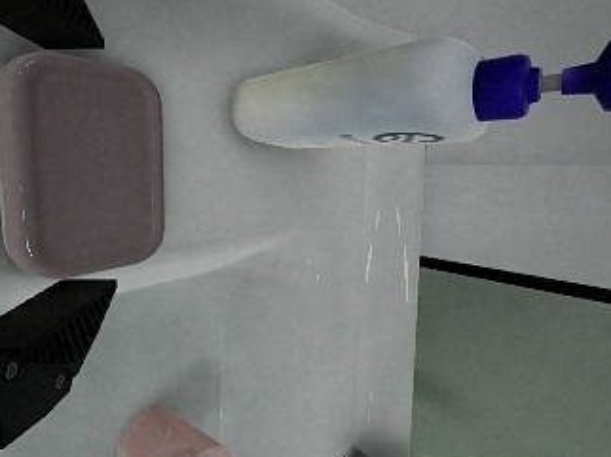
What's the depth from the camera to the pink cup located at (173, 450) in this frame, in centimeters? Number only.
31.9
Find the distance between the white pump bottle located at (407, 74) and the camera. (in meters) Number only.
0.173
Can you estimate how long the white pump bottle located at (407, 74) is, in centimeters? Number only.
14.9
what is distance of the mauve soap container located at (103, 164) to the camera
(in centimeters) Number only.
16.8
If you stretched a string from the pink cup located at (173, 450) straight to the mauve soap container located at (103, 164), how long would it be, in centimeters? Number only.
28.6
